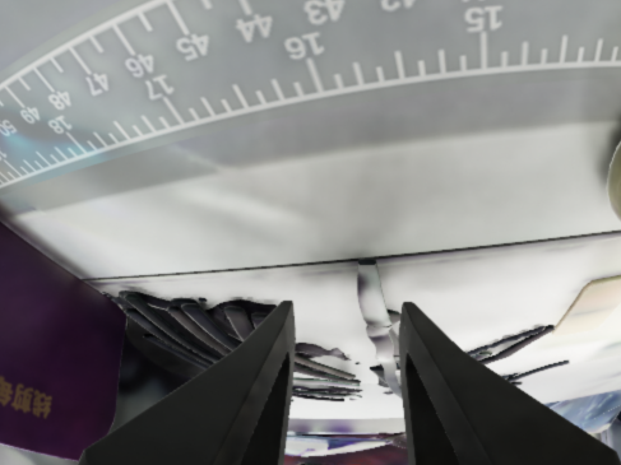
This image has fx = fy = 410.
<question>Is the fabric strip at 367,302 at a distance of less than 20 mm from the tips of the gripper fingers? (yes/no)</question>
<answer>yes</answer>
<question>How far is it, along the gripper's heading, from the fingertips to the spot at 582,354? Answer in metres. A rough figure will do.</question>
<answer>0.06 m</answer>
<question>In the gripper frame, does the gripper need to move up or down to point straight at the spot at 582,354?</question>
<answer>down</answer>
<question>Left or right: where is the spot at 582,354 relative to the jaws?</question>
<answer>right</answer>
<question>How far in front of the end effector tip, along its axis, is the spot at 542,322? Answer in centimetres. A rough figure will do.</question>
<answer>3 cm</answer>
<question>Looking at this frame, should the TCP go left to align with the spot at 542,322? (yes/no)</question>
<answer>no</answer>
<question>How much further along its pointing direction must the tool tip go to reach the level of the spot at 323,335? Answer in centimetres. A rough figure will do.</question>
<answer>3 cm</answer>
